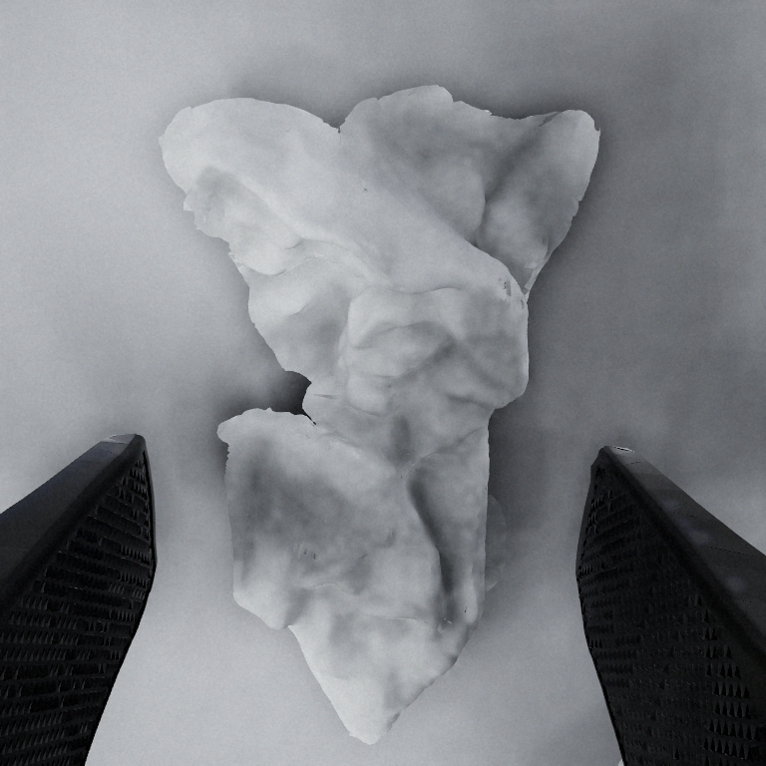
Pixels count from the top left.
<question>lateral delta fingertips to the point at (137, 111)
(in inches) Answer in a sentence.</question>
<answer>The TCP must translate sideways to align with the point at (137, 111), by 1.2 in to the left.</answer>
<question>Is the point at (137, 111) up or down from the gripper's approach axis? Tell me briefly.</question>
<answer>Move the gripper up.</answer>
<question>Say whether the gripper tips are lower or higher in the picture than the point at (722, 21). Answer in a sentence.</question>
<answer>The gripper tips are lower in the picture.</answer>
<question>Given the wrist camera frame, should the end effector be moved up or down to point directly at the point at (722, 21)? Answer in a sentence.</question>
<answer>To face the point at (722, 21) head-on, the arm should shift in its camera frame up.</answer>
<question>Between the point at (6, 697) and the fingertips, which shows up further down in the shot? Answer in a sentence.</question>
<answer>In the shot, the point at (6, 697) appears further down.</answer>
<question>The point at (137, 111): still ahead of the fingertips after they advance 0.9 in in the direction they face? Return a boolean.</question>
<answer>false</answer>
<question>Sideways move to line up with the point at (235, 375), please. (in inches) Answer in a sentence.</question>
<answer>Lining my fingers up with the point at (235, 375) takes a sideways move of 0.8 in to the left.</answer>
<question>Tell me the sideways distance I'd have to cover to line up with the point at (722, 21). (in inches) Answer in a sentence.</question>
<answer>The lateral shift required before the jaws line up with the point at (722, 21) is 1.8 in to the right.</answer>
